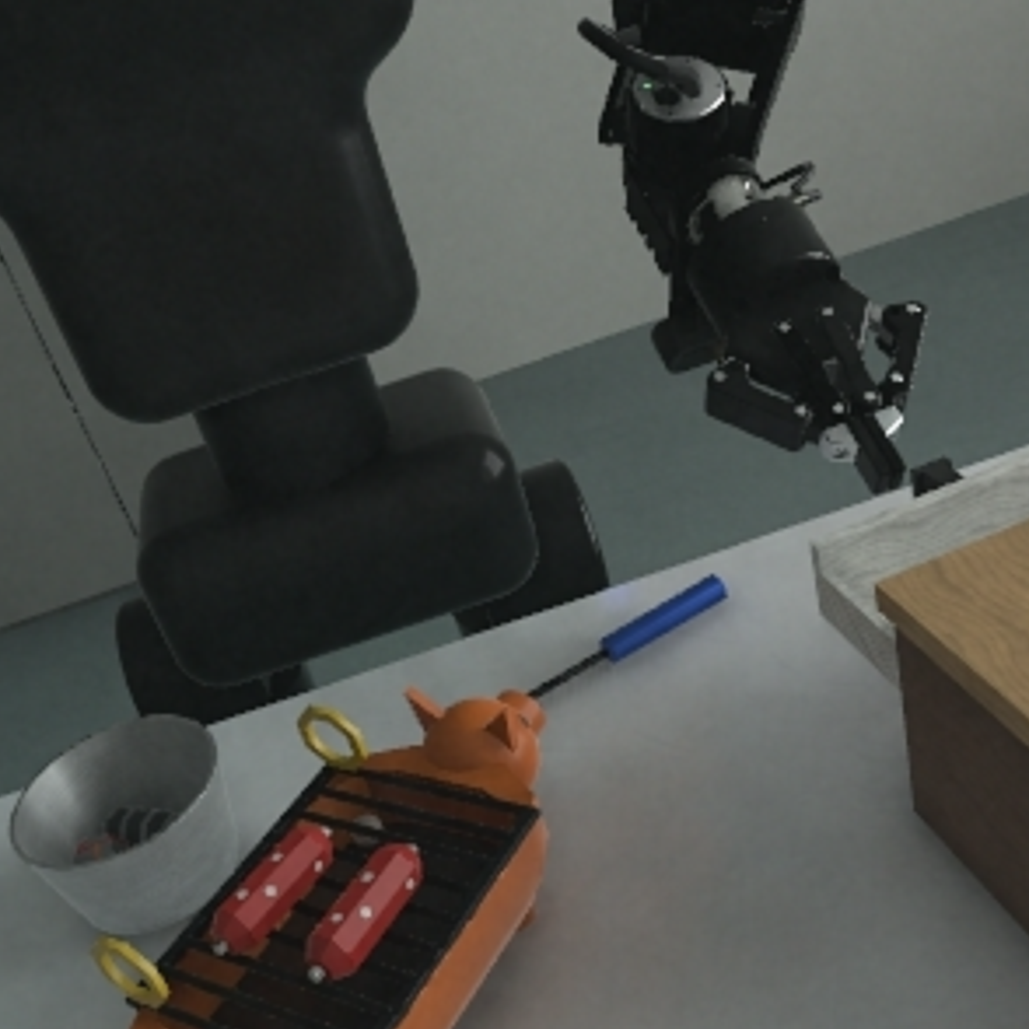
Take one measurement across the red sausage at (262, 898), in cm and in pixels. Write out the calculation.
Actual size ≈ 7.1 cm
Endpoints: (214, 951), (328, 829)
Size in pixels = sqrt((328 - 214)^2 + (951 - 829)^2) = 167 px
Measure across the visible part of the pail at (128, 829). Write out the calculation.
Actual size ≈ 10.5 cm
Endpoints: (63, 895), (216, 742)
Size in pixels = sqrt((216 - 63)^2 + (895 - 742)^2) = 216 px
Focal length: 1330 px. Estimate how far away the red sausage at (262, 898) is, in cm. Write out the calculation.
Distance = focal length * actual size / size in pixels = 1330 * 7.1 / 167 = 56.5 cm
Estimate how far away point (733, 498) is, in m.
2.251
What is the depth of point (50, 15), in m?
0.670
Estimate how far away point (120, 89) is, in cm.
69.5
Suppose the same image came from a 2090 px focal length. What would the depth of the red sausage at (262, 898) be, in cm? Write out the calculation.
Distance = focal length * actual size / size in pixels = 2090 * 7.1 / 167 = 88.9 cm
